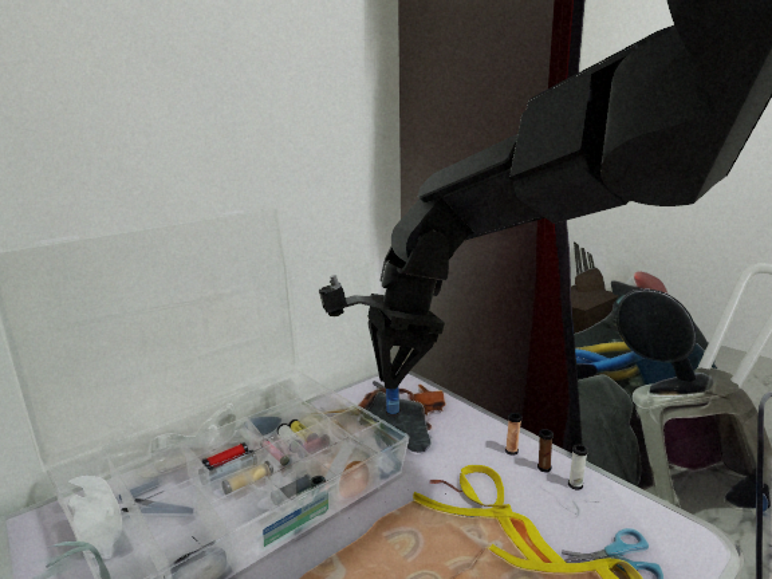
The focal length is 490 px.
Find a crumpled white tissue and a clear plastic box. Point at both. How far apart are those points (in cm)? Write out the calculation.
Crumpled white tissue: at (93, 508), depth ~ 51.5 cm
Clear plastic box: at (97, 325), depth ~ 58.2 cm
Difference across the image ~ 19.3 cm
Depth difference = 58.2 - 51.5 = 6.7 cm
Total distance = sqrt(difference across the image**2 + depth difference**2) = sqrt(19.3**2 + 6.7**2) = 20.4 cm
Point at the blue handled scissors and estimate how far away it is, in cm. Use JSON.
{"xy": [618, 547], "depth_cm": 51.2}
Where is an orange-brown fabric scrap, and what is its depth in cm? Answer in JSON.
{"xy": [436, 400], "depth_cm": 80.1}
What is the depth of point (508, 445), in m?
0.67
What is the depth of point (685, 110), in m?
0.32
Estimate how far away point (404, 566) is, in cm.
48.3
